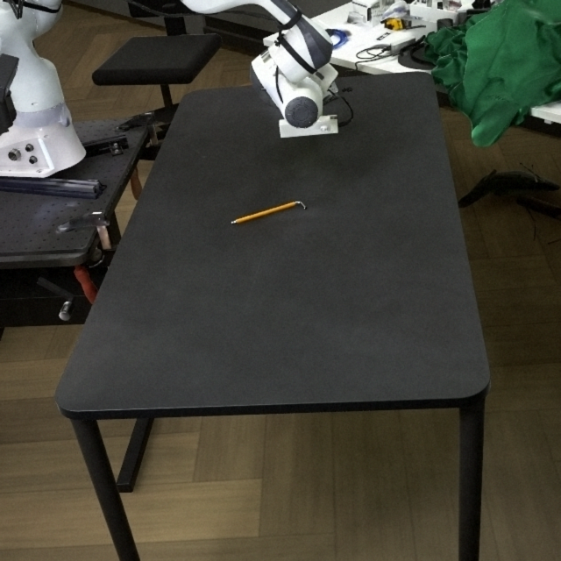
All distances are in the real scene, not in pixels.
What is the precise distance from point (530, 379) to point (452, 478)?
42.8 centimetres

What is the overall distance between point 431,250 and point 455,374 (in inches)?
13.77

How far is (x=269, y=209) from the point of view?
5.714 ft

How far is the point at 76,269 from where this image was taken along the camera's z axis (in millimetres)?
1805

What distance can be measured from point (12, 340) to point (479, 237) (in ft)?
5.39

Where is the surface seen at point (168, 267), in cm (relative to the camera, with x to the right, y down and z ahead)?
(-21.8, -2.5, 162.0)

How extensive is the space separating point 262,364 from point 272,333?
7.9 centimetres

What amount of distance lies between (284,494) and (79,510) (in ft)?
1.74

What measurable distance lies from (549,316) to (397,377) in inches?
55.81

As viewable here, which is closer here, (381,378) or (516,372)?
(381,378)

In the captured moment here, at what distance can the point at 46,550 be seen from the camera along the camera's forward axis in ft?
6.71

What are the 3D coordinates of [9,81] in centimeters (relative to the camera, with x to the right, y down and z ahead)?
(-48.9, -35.9, 149.9)

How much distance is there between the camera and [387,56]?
2423mm

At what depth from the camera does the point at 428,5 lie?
106.47 inches

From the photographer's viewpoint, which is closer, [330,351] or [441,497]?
[330,351]

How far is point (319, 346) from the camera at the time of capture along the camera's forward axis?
1.37 m

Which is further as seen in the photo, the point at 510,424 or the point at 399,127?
the point at 510,424

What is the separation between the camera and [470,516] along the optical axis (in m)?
1.41

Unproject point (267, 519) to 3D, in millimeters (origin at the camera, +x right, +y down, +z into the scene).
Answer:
(-31, 587, 2043)

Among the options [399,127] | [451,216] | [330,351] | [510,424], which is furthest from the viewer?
[510,424]

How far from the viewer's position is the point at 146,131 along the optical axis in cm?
215.1

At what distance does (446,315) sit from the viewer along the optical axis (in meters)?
1.40

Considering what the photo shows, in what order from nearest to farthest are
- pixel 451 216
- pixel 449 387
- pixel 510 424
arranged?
pixel 449 387
pixel 451 216
pixel 510 424
